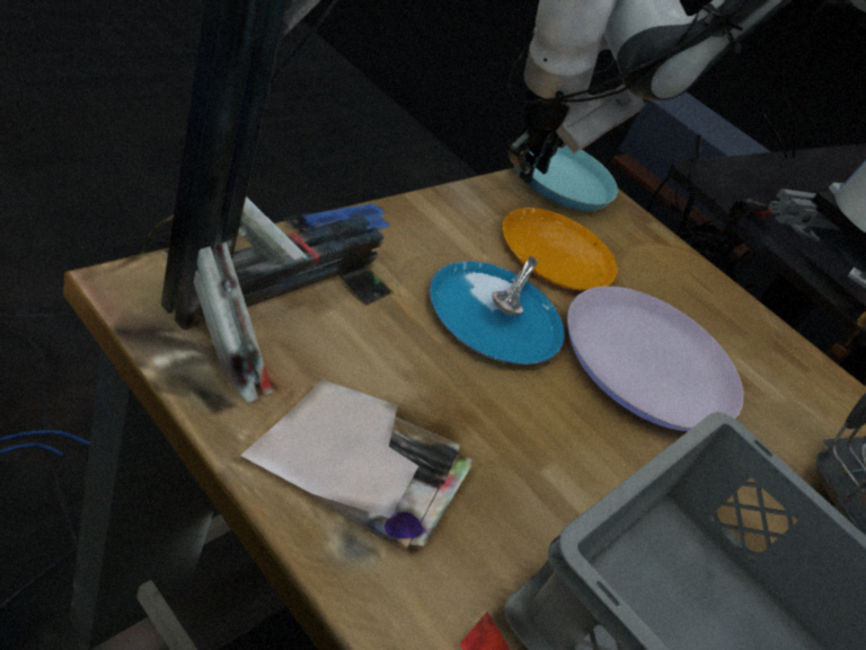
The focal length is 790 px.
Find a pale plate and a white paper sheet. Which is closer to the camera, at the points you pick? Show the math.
Pale plate: pixel (630, 341), depth ≈ 103.0 cm
White paper sheet: pixel (323, 438), depth ≈ 72.4 cm
Comparison: 72.4 < 103.0
Closer: white paper sheet
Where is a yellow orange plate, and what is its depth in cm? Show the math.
Pixel: (545, 234)
Opposite edges: (503, 221), (615, 278)
Size in pixels = √((615 − 503)² + (278 − 221)²) = 126 px
True size ≈ 17.8 cm
Depth = focal length × true size / size in pixels = 790 × 17.8 / 126 = 111.6 cm
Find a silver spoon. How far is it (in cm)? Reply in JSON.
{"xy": [503, 301], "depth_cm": 98.4}
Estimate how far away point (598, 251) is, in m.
1.166
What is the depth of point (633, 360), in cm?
100.1
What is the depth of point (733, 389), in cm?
101.5
